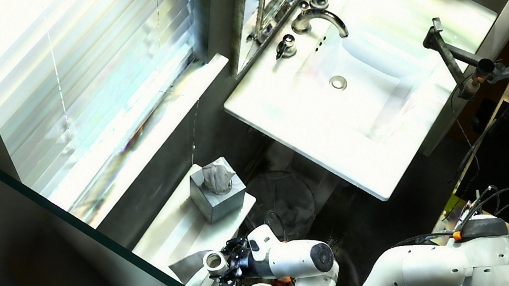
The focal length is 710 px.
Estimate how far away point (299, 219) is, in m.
2.681
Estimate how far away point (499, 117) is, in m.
2.159
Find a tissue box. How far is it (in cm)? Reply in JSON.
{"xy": [211, 207], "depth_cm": 191.7}
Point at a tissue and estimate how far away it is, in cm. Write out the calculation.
Position in the image: (214, 181)
Edges: (205, 184), (231, 169)
Span in the image = sqrt((231 - 205)^2 + (184 - 169)^2) = 30 px
True span: about 8.4 cm
Distance from the camera = focal length * true span / span in the image = 710 * 8.4 / 30 = 198.8 cm
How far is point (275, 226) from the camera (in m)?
2.746
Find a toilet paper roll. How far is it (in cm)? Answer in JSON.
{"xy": [214, 257], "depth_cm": 185.9}
